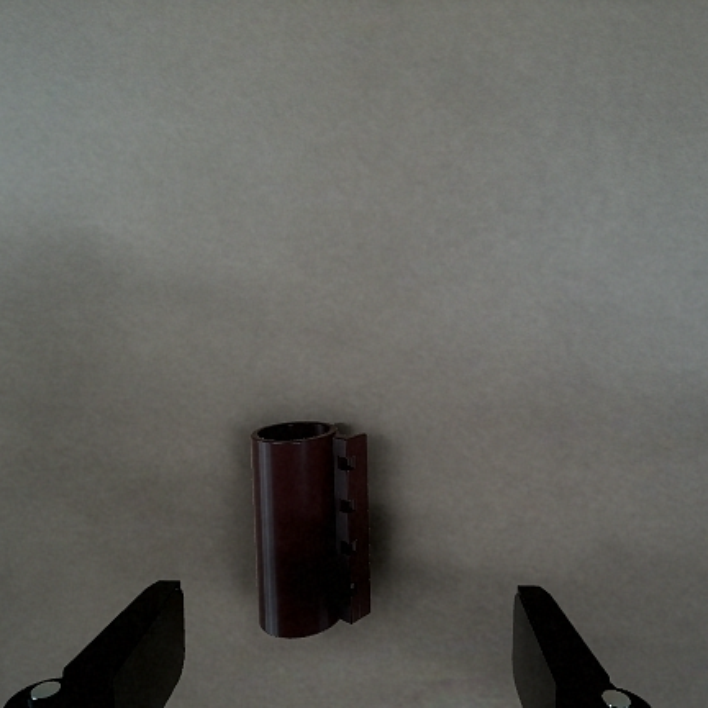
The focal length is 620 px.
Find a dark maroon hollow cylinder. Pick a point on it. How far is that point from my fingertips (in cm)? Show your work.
Where the fingertips would meet: at (351, 606), depth ≈ 15.8 cm
Dark maroon hollow cylinder: at (299, 553), depth ≈ 18.5 cm
Forward = object depth - fingertip depth = 18.5 - 15.8 = 2.7 cm
Right of the fingertips ≈ -1.7 cm
Down from the fingertips ≈ -0.5 cm
Total distance = sqrt(forward^2 + right^2 + down^2) = sqrt(2.7^2 + (-1.7)^2 + (-0.5)^2) = 3.2 cm
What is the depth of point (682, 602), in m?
0.213
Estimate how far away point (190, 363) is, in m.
0.207
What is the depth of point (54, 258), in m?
0.204
